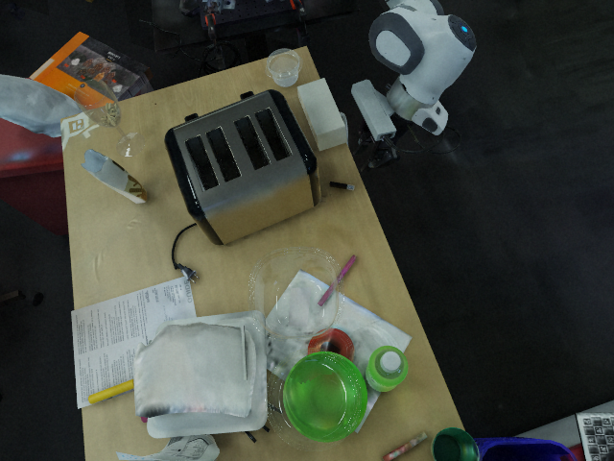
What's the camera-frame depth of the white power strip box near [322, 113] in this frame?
Maybe 1.10 metres.

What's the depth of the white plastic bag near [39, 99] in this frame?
Maybe 1.31 metres.

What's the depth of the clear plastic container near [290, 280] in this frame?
Maybe 0.98 metres.

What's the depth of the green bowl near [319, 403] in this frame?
Maybe 0.80 metres.

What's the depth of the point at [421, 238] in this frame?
Maybe 1.80 metres.

